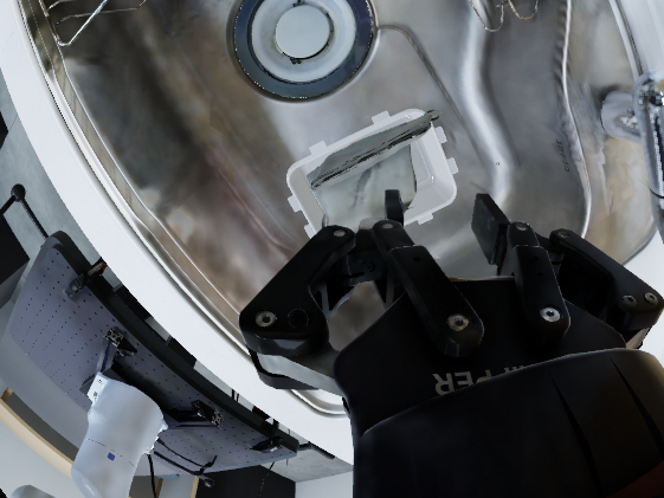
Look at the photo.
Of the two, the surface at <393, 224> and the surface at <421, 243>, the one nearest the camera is the surface at <393, 224>.
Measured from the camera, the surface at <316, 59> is 381 mm away.
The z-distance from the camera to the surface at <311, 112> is 390 mm.
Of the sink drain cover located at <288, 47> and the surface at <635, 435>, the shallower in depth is the surface at <635, 435>.
